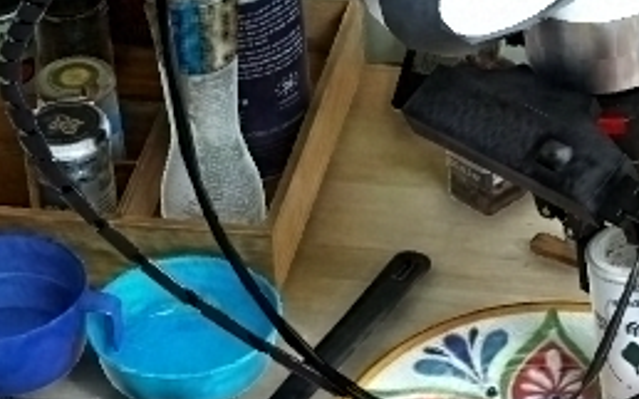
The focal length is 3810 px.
Q: Who's closer to the camera, the spot at (100, 100) or the spot at (637, 162)? Answer in a sentence.
A: Of the spot at (100, 100) and the spot at (637, 162), the one in front from the camera's view is the spot at (637, 162).
Q: please estimate depth for the spot at (266, 90)
Measure in feet. Answer in a sentence.
A: Looking through the camera, the spot at (266, 90) is about 7.8 ft away.
Q: Compute the depth of the dark blue bowl @ (1, 313) in camera coordinates. Measure in feet. Answer in a sentence.
A: The distance between the lens and the dark blue bowl @ (1, 313) is 7.7 ft.
